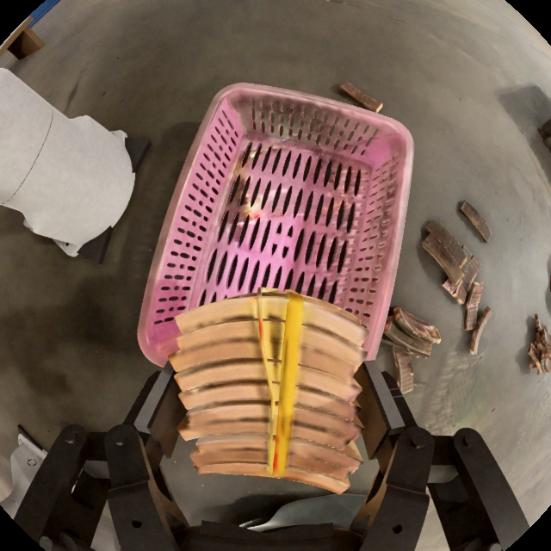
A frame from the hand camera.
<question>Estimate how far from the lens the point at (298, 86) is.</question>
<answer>approximately 27 cm</answer>
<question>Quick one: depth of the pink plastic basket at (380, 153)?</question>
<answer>approximately 23 cm</answer>
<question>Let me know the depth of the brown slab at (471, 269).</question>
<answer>approximately 25 cm</answer>
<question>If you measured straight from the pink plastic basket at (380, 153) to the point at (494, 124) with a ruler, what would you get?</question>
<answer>approximately 32 cm</answer>
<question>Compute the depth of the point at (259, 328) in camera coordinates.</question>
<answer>approximately 8 cm</answer>
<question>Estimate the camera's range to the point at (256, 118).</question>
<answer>approximately 23 cm</answer>
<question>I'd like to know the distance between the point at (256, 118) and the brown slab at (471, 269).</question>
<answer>approximately 32 cm</answer>
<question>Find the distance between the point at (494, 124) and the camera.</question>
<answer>approximately 26 cm</answer>
